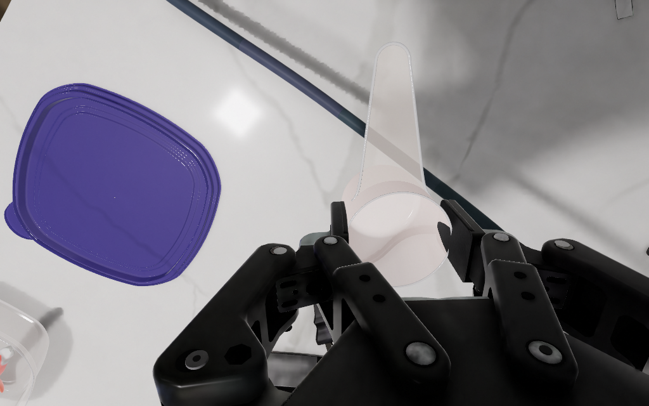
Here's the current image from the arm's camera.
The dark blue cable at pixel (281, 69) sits 0.235 m from the camera.
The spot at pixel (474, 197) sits 0.320 m from the camera.
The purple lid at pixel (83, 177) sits 0.311 m from the camera.
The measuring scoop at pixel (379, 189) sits 0.150 m from the camera.
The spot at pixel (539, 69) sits 0.278 m from the camera.
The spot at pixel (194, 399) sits 0.072 m from the camera.
